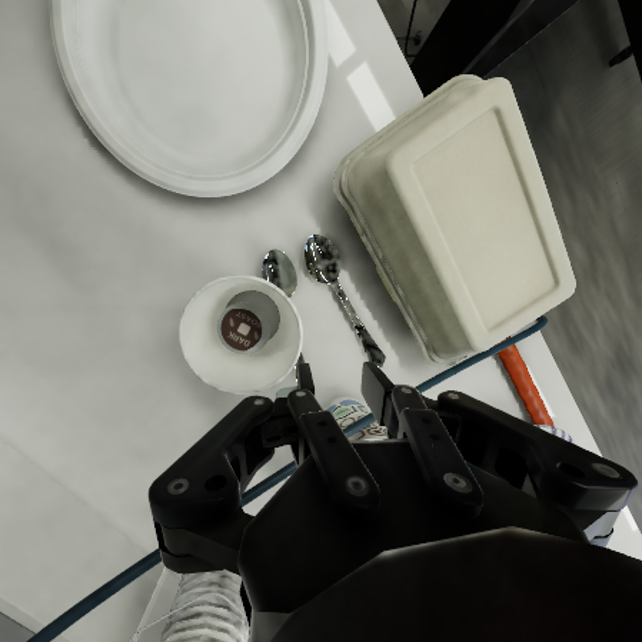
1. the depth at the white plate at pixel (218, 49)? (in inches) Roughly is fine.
11in.
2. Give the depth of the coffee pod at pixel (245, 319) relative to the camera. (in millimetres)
253mm.
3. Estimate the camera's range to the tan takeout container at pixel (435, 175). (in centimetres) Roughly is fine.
25cm.
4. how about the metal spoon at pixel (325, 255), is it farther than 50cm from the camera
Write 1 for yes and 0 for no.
0
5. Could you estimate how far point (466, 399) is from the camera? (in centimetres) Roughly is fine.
12cm.
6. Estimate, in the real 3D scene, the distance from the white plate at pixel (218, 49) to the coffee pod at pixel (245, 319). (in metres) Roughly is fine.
0.24m.
